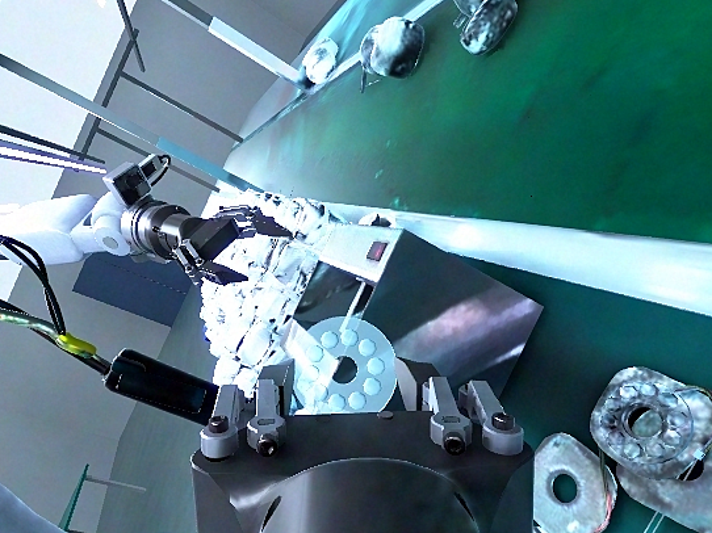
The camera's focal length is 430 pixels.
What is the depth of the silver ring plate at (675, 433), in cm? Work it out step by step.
Physical span ≈ 5.6 cm
Edge pixels: (631, 471), (676, 382)
Apparent span = √((676 − 631)² + (471 − 382)²) = 100 px
Distance from the camera = focal length × physical span ÷ apparent span = 430 × 5.6 ÷ 100 = 24.1 cm
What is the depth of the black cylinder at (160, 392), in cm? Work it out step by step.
Physical span ≈ 3.6 cm
Edge pixels: (155, 407), (170, 366)
Apparent span = √((170 − 155)² + (407 − 366)²) = 44 px
Distance from the camera = focal length × physical span ÷ apparent span = 430 × 3.6 ÷ 44 = 35.2 cm
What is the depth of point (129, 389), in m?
0.345
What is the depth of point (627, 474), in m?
0.244
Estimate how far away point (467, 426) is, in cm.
11.7
